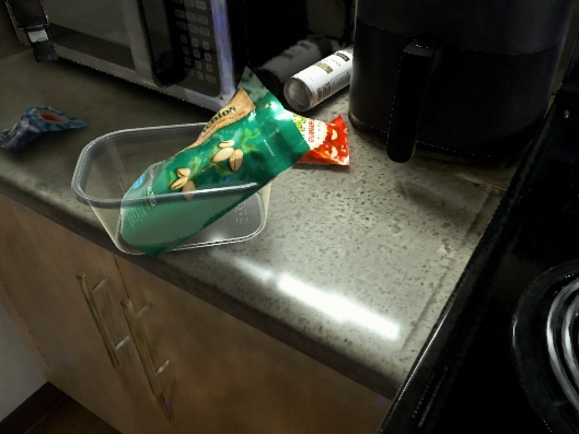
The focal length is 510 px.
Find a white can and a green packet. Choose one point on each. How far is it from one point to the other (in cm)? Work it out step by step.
White can: pixel (294, 88), depth ≈ 74.4 cm
Green packet: pixel (235, 140), depth ≈ 49.0 cm
Offset across the image ≈ 10.8 cm
Depth offset = 74.4 - 49.0 = 25.4 cm
Straight-line distance = sqrt(offset across the image^2 + depth offset^2) = sqrt(10.8^2 + 25.4^2) = 27.6 cm
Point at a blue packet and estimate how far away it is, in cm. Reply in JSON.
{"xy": [36, 119], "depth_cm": 66.9}
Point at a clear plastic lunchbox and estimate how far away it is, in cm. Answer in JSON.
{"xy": [101, 188], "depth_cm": 52.4}
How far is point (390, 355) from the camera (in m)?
0.429
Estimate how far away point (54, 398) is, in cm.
126.6
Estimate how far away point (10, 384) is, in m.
1.134
